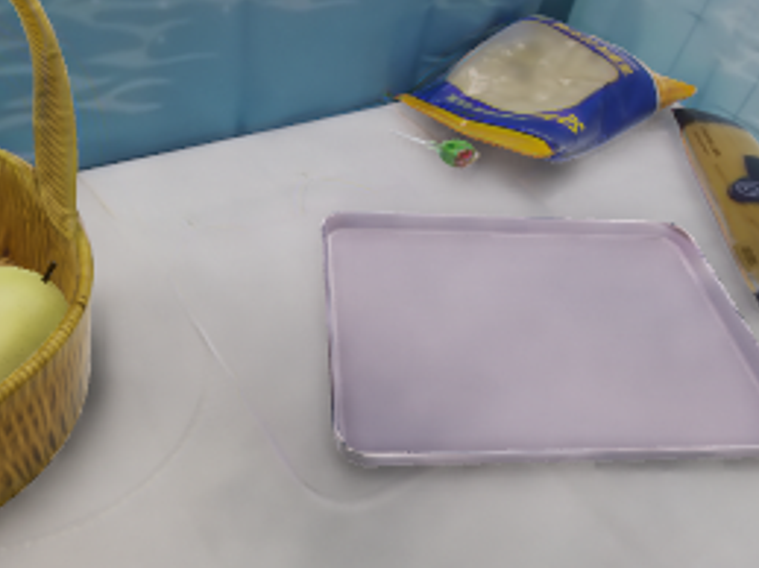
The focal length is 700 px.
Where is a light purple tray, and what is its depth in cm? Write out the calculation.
Pixel: (443, 297)
Edge pixels: (328, 338), (755, 338)
Size in pixels = 755 - 328 = 427 px
Actual size ≈ 30.0 cm
Distance = focal length * actual size / size in pixels = 700 * 30.0 / 427 = 49.2 cm
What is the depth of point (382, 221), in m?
0.534
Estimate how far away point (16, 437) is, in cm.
33.0
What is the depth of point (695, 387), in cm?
46.2
